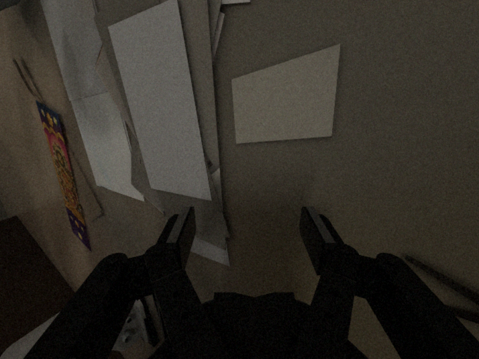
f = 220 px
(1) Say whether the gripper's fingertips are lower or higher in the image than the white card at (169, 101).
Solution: Lower.
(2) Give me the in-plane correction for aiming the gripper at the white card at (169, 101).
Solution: 92 mm left, then 64 mm up.
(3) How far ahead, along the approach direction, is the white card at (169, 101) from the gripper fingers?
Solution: About 150 mm.
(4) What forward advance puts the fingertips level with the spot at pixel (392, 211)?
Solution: About 25 mm.
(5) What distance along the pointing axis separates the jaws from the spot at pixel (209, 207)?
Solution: About 127 mm.
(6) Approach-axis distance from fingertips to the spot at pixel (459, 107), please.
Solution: About 15 mm.
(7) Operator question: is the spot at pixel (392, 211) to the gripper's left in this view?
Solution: No.
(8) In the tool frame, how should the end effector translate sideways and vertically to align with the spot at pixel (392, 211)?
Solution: 119 mm right, then 11 mm down.
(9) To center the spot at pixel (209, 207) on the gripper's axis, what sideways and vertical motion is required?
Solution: 46 mm left, then 72 mm down.
